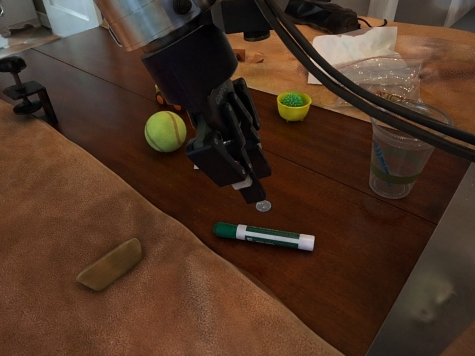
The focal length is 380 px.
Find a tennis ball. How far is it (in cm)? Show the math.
Position in the image: (163, 131)
Edges: (144, 131), (186, 131)
Span in the image = 186 − 144 = 42 px
True span ≈ 6.3 cm
Depth = focal length × true span / span in the image = 380 × 6.3 / 42 = 57.0 cm
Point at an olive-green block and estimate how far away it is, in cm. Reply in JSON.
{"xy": [121, 262], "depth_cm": 41.9}
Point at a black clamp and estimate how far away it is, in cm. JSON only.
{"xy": [34, 88], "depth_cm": 63.6}
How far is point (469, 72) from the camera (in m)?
0.76
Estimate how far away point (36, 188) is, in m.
0.54
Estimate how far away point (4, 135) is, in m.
0.64
